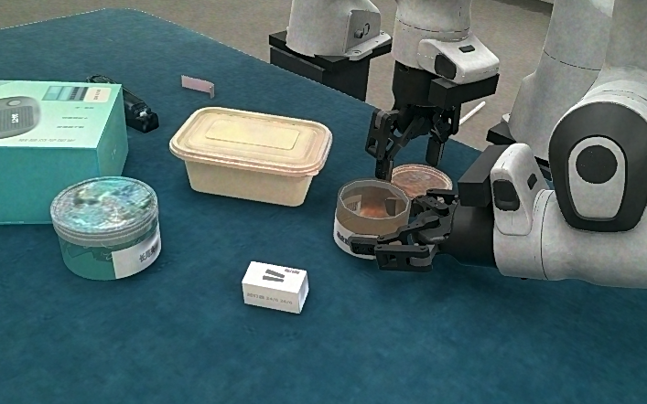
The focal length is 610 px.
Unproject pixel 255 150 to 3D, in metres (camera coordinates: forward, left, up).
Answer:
(0.729, 0.080, 0.061)

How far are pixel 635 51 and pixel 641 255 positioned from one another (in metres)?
0.195

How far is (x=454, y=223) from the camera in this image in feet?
1.976

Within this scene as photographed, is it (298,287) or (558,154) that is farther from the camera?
(298,287)

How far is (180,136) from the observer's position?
748mm

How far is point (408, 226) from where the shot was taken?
2.086ft

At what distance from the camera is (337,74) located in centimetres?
116.3

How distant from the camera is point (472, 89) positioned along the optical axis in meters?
0.691

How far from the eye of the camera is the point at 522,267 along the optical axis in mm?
567

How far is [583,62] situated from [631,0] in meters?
0.280

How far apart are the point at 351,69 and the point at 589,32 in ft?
1.647

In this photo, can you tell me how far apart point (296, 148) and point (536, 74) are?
0.390m

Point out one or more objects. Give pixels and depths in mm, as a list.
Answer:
- small white box (277,284): 596 mm
- cream lunch box (257,181): 738 mm
- clear round jar (93,257): 608 mm

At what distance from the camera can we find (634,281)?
515 mm

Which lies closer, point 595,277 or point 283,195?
point 595,277

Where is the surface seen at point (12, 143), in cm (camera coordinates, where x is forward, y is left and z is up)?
(65.2, 32.0, 6.1)

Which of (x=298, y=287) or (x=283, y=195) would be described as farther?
(x=283, y=195)

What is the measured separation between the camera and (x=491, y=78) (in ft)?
2.308
